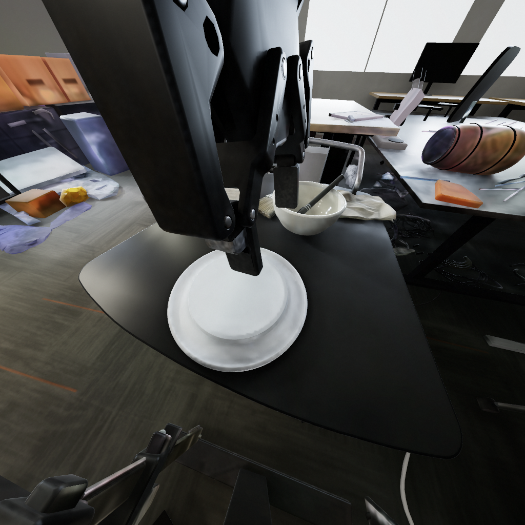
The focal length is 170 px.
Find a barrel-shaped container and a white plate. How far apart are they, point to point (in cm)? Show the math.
Barrel-shaped container: pixel (505, 152), depth ≈ 78.8 cm
White plate: pixel (223, 326), depth ≈ 19.8 cm
Difference across the image ≈ 133.1 cm
Depth difference = 78.8 − 19.8 = 59.0 cm
Distance = √(difference across the image² + depth difference²) = √(133.1² + 59.0²) = 145.6 cm
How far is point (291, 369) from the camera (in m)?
0.183
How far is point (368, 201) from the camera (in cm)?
40.9
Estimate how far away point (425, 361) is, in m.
0.191
